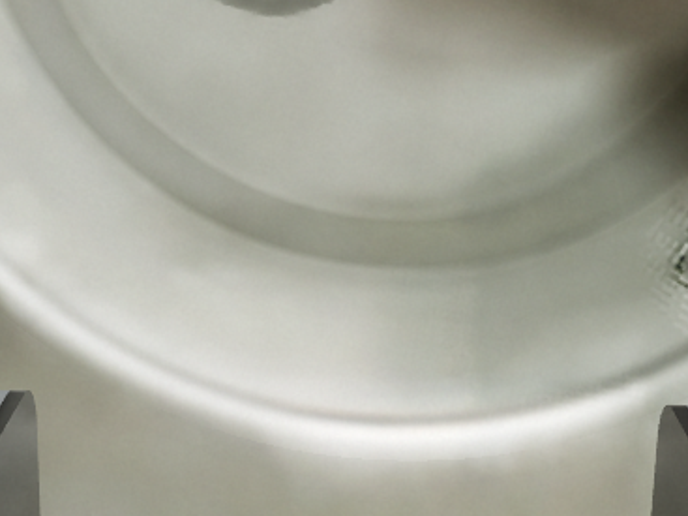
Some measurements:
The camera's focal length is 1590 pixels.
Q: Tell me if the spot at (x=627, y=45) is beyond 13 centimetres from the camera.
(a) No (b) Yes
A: b
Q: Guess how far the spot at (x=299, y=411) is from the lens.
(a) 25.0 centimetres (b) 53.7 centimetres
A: a
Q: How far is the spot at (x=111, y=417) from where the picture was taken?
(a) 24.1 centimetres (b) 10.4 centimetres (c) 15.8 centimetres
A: a
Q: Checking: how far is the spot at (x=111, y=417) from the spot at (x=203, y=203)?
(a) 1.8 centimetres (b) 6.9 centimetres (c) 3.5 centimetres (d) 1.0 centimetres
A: c
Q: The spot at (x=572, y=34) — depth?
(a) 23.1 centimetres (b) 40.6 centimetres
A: a
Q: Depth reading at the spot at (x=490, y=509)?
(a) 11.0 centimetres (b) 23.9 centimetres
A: b
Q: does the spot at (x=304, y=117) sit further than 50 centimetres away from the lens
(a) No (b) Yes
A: a
